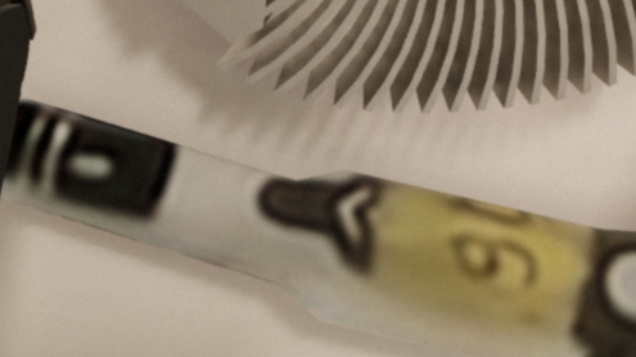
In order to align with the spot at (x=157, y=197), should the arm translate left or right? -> left
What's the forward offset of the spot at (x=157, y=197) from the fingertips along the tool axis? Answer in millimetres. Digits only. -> 9
